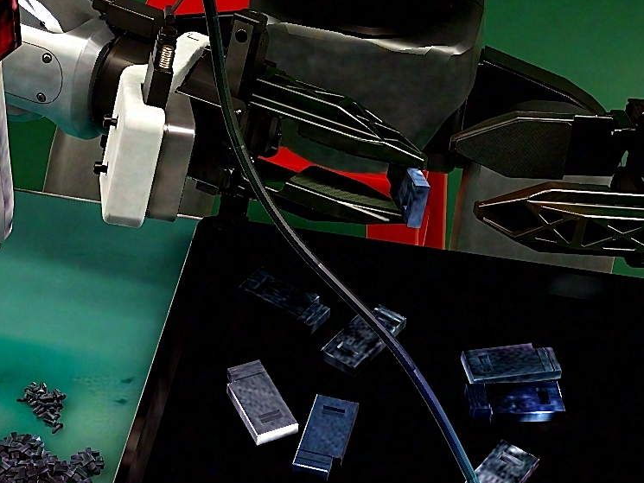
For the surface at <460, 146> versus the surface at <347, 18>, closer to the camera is the surface at <460, 146>.
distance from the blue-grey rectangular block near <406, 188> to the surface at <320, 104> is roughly 2in
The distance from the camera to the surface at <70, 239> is 31in.
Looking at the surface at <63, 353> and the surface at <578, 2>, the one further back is the surface at <578, 2>.
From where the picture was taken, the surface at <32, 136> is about 79in away.
